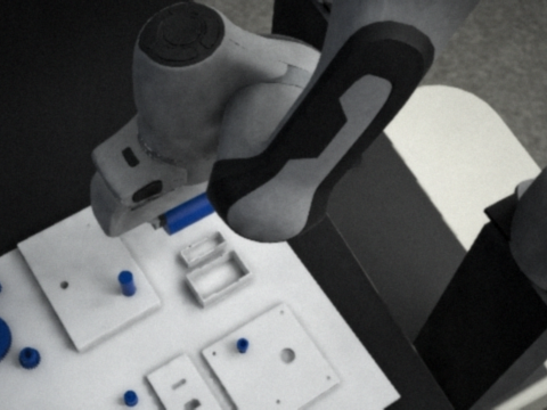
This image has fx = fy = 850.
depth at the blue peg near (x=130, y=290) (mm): 947
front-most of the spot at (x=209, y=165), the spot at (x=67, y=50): spot at (x=209, y=165)
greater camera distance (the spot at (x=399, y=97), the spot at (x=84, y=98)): spot at (x=84, y=98)
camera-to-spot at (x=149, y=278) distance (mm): 985
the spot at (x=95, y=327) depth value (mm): 938
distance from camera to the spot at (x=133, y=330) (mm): 953
